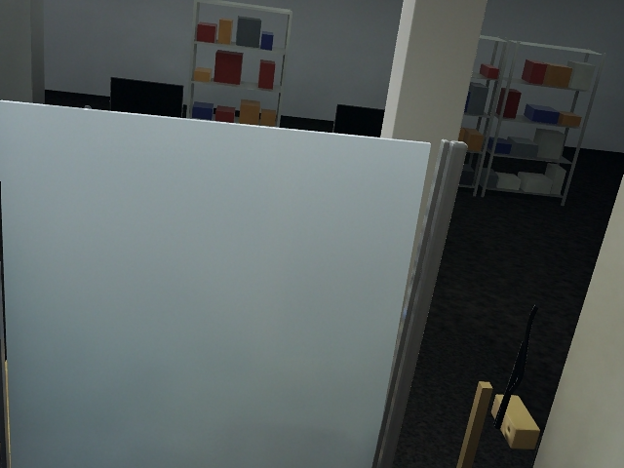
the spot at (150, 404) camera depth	1.79 meters
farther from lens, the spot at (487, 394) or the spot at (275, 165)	The spot at (487, 394)
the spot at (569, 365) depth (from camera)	2.35 meters
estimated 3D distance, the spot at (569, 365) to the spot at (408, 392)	0.80 meters
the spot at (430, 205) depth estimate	1.64 meters
